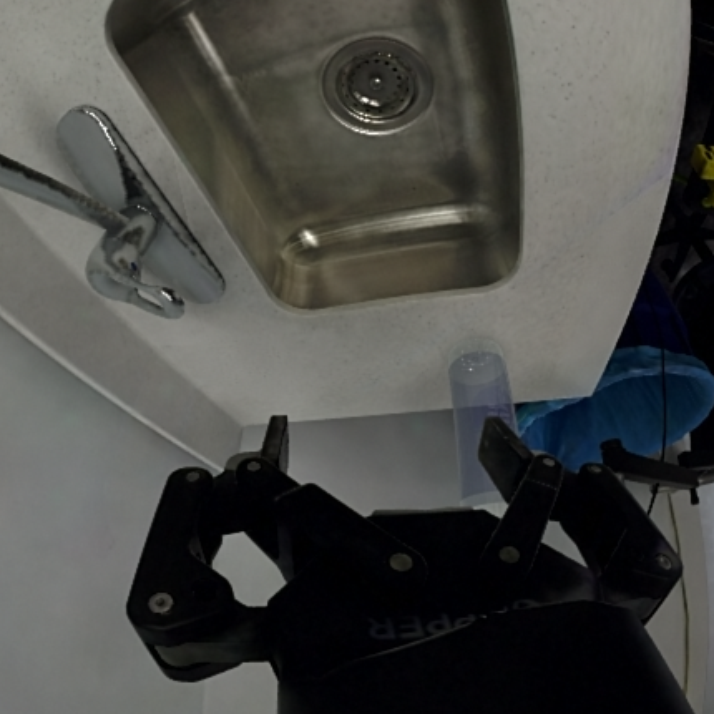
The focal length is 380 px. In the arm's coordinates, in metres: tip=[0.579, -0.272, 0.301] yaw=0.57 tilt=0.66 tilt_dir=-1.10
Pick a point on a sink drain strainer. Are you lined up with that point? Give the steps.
Sink drain strainer: pixel (379, 73)
Where the gripper would land if lowered vertically: (375, 124)
Error right in the image ≈ 0.001 m
Error up in the image ≈ 0.057 m
Image right, in the arm's axes = (cos(yaw), sin(yaw)) = (cos(0.57), sin(0.57)) = (0.842, 0.540)
Image up, in the arm's axes = (-sin(yaw), cos(yaw)) = (-0.540, 0.842)
Move = error right · image right + error up · image up = 0.001 · (0.842, 0.540) + 0.057 · (-0.540, 0.842) = (-0.030, 0.049) m
New position = tip + move = (0.579, -0.272) + (-0.030, 0.049) = (0.549, -0.223) m
Distance to move = √((-0.030)² + 0.049²) = 0.057 m
Lined up (within 0.02 m)? 0.057 ≥ 0.02, so no
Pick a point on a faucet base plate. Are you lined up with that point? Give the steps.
Faucet base plate: pixel (103, 168)
Where the gripper would land if lowered vertically: (375, 124)
Error right in the image ≈ -0.228 m
Error up in the image ≈ 0.034 m, ignoring height (the point only appears below the landing spot because of the viewpoint)
Image right, in the arm's axes = (cos(yaw), sin(yaw)) = (cos(0.57), sin(0.57)) = (0.842, 0.540)
Image up, in the arm's axes = (-sin(yaw), cos(yaw)) = (-0.540, 0.842)
Move = error right · image right + error up · image up = -0.228 · (0.842, 0.540) + 0.034 · (-0.540, 0.842) = (-0.210, -0.094) m
New position = tip + move = (0.579, -0.272) + (-0.210, -0.094) = (0.369, -0.366) m
Distance to move = √((-0.210)² + (-0.094)²) = 0.230 m
Lined up (within 0.02 m)? 0.230 ≥ 0.02, so no
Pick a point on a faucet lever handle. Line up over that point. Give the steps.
Faucet lever handle: pixel (125, 263)
Where the gripper would land if lowered vertically: (375, 124)
Error right in the image ≈ -0.182 m
Error up in the image ≈ -0.010 m
Image right, in the arm's axes = (cos(yaw), sin(yaw)) = (cos(0.57), sin(0.57)) = (0.842, 0.540)
Image up, in the arm's axes = (-sin(yaw), cos(yaw)) = (-0.540, 0.842)
Move = error right · image right + error up · image up = -0.182 · (0.842, 0.540) + (-0.010) · (-0.540, 0.842) = (-0.148, -0.107) m
New position = tip + move = (0.579, -0.272) + (-0.148, -0.107) = (0.431, -0.379) m
Distance to move = √((-0.148)² + (-0.107)²) = 0.183 m
Already lined up (within 0.02 m)? 0.183 ≥ 0.02, so no
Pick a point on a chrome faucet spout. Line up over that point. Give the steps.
Chrome faucet spout: pixel (78, 205)
Where the gripper would land if lowered vertically: (375, 124)
Error right in the image ≈ -0.212 m
Error up in the image ≈ 0.038 m, ignoring height (the point only appears below the landing spot because of the viewpoint)
Image right, in the arm's axes = (cos(yaw), sin(yaw)) = (cos(0.57), sin(0.57)) = (0.842, 0.540)
Image up, in the arm's axes = (-sin(yaw), cos(yaw)) = (-0.540, 0.842)
Move = error right · image right + error up · image up = -0.212 · (0.842, 0.540) + 0.038 · (-0.540, 0.842) = (-0.199, -0.082) m
New position = tip + move = (0.579, -0.272) + (-0.199, -0.082) = (0.380, -0.354) m
Distance to move = √((-0.199)² + (-0.082)²) = 0.215 m
Already lined up (within 0.02 m)? 0.215 ≥ 0.02, so no
